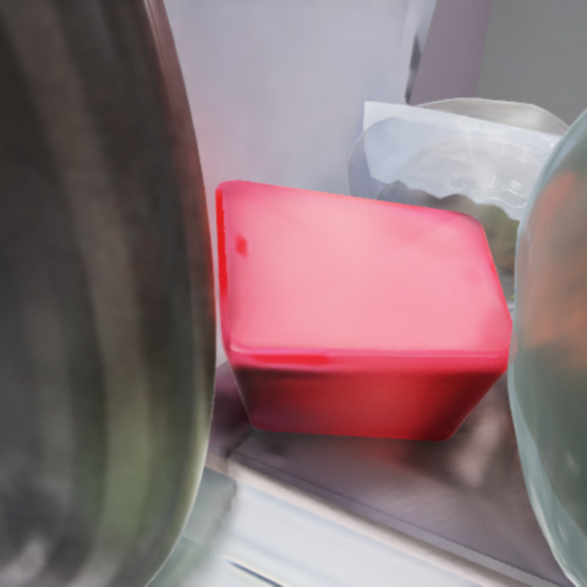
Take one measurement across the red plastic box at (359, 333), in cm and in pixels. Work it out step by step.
True span: about 9.5 cm
Opposite edges: (353, 436), (367, 199)
Apparent span = sqrt((367 - 353)^2 + (436 - 199)^2) = 237 px
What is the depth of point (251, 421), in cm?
20.0
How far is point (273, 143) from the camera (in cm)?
29.2
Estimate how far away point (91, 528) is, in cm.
19.7
